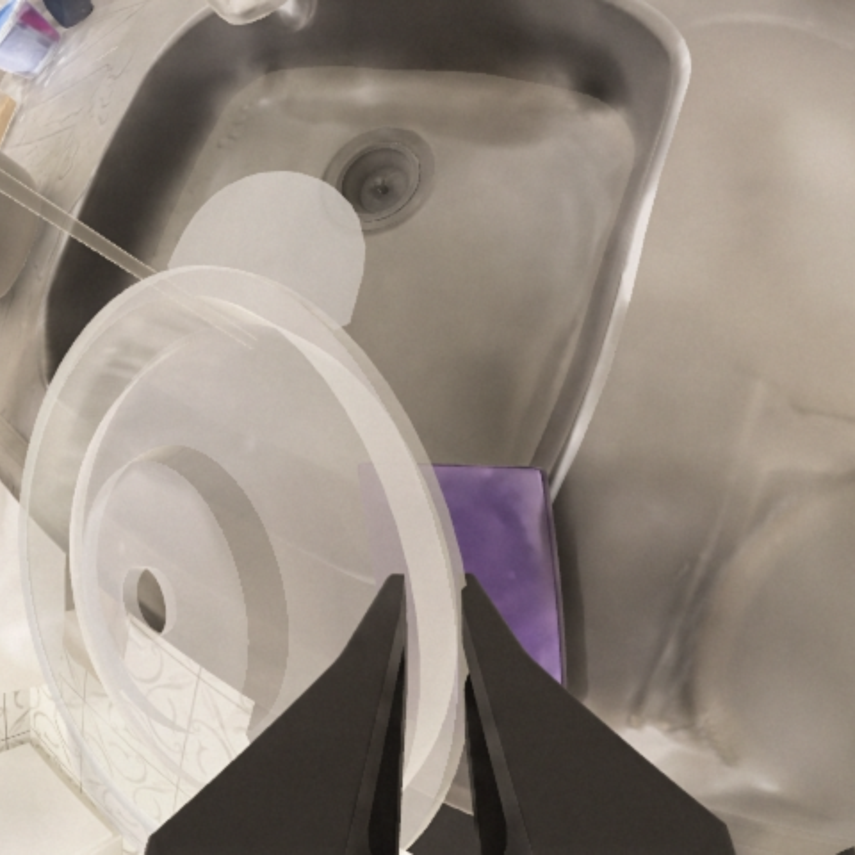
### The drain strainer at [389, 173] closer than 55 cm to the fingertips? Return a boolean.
true

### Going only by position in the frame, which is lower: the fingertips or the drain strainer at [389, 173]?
the fingertips

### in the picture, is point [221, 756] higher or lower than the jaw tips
lower

